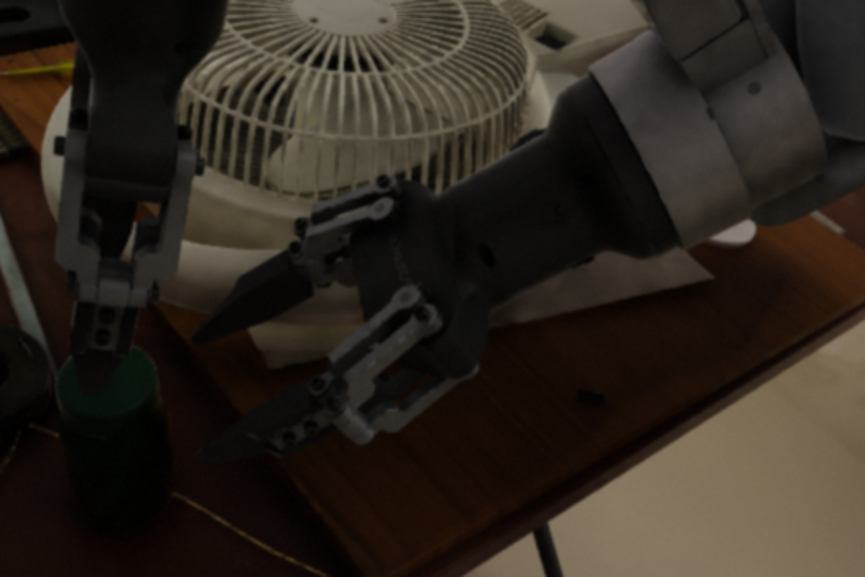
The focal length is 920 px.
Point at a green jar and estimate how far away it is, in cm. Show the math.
Pixel: (124, 495)
Endpoints: (67, 475), (172, 458)
Span in pixels = √((172 − 67)² + (475 − 458)²) = 106 px
Physical span ≈ 4.5 cm
Depth = focal length × physical span / span in pixels = 920 × 4.5 / 106 = 39.1 cm
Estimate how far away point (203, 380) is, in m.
0.495
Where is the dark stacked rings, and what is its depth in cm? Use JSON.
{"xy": [9, 400], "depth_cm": 44.9}
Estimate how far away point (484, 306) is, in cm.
33.4
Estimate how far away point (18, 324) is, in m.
0.506
